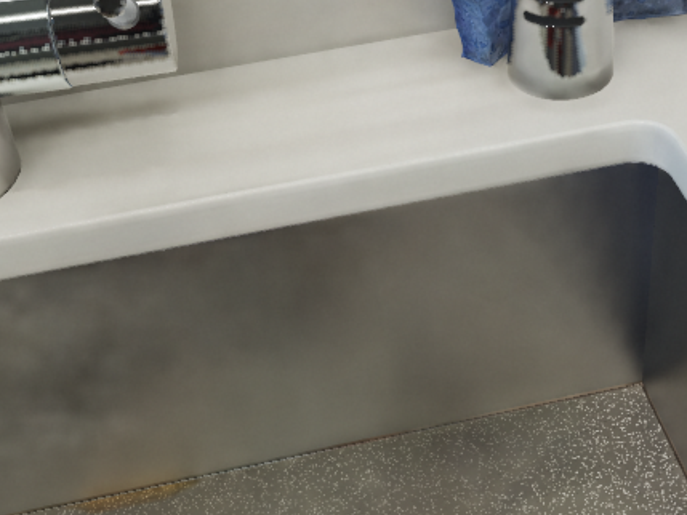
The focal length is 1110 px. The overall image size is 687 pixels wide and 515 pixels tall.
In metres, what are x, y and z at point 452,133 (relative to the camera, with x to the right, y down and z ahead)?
(0.043, -0.049, 0.438)

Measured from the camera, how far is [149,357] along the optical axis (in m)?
0.48

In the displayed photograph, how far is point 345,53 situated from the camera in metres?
0.49

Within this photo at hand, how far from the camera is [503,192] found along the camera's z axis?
0.45m

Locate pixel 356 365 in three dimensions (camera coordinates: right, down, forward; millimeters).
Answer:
(6, 48, 502)

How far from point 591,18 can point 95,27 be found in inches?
7.37

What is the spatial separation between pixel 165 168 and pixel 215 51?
71 millimetres

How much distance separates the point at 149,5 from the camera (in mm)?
389

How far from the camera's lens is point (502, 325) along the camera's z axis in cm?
50.1

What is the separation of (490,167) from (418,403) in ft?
0.46

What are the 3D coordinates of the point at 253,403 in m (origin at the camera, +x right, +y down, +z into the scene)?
(-0.040, 0.065, 0.507)

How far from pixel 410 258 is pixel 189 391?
0.379ft

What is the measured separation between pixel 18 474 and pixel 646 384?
0.30m

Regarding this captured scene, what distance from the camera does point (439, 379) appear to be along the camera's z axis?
0.52m

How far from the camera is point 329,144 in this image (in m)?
0.44

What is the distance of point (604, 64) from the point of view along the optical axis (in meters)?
0.44

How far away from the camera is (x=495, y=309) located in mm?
493

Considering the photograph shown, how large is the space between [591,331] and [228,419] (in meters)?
0.17
